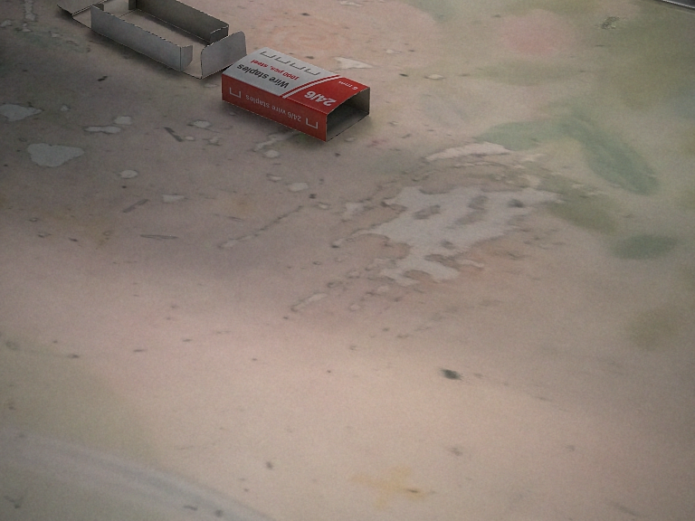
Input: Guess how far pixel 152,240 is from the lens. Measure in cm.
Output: 86.5 centimetres
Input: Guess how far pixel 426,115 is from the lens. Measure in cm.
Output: 95.5 centimetres
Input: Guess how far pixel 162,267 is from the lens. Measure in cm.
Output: 85.0 centimetres
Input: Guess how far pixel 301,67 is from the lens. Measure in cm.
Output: 95.2 centimetres
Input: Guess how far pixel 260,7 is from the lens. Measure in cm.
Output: 102.4 centimetres
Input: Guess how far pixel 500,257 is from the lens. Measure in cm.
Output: 87.0 centimetres
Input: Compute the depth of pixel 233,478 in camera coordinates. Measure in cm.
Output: 75.2 centimetres
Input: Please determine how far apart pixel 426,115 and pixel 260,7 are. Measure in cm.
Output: 11.0 centimetres
